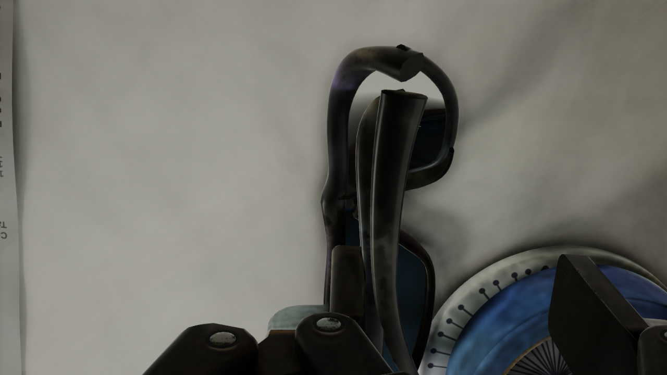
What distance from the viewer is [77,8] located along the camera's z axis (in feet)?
0.709

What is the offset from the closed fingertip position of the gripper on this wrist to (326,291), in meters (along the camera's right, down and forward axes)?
(-0.032, 0.013, 0.070)

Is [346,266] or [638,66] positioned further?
[638,66]

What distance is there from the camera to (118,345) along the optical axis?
0.254 m

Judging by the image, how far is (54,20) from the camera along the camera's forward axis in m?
0.217

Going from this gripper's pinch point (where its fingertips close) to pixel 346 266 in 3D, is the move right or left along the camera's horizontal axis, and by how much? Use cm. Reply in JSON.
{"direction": "left", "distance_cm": 2.7}

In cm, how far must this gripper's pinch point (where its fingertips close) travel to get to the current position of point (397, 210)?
2.5

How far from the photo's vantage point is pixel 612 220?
0.794 ft

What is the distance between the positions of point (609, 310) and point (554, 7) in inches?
4.66

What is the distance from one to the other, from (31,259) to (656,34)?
0.746 ft

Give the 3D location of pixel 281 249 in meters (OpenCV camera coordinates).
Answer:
(-0.019, 0.022, 0.243)

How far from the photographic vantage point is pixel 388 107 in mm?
166

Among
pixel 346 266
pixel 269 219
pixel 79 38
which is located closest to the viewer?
pixel 346 266

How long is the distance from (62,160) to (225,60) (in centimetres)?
6.6

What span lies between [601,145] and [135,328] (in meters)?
0.180

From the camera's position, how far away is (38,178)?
23.3 cm

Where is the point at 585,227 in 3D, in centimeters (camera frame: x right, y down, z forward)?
(9.0, 1.4, 24.3)

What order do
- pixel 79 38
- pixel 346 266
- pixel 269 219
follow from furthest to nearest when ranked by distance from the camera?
1. pixel 269 219
2. pixel 79 38
3. pixel 346 266

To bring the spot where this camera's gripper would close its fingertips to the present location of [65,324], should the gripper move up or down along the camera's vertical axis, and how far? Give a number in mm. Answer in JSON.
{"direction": "down", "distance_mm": 27}

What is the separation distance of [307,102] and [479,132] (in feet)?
0.194

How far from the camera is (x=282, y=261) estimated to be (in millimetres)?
245

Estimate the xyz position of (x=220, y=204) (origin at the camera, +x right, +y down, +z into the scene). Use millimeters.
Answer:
(-40, 6, 238)

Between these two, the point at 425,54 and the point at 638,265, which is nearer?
the point at 425,54

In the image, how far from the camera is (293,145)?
231 mm

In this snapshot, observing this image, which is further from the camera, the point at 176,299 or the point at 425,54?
the point at 176,299

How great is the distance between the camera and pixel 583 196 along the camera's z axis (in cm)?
23.9

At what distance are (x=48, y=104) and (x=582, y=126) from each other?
18.0 centimetres
